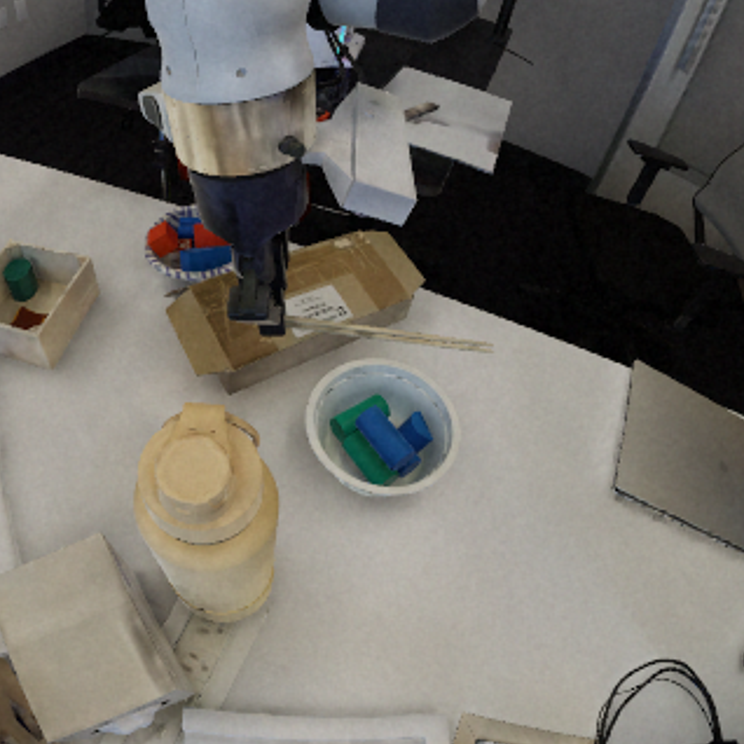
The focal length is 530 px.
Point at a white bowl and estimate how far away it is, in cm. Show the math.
Pixel: (342, 382)
Edge pixels: (307, 426), (460, 426)
Apparent size = 460 − 307 = 153 px
Actual size ≈ 15.4 cm
Depth = focal length × actual size / apparent size = 530 × 15.4 / 153 = 53.3 cm
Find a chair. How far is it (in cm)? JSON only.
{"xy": [656, 279], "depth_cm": 131.9}
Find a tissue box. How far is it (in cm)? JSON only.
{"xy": [87, 635], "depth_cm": 28.9}
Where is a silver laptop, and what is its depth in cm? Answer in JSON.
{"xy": [682, 457], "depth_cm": 60.0}
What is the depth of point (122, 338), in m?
0.59
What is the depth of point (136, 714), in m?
0.29
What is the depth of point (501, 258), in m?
2.05
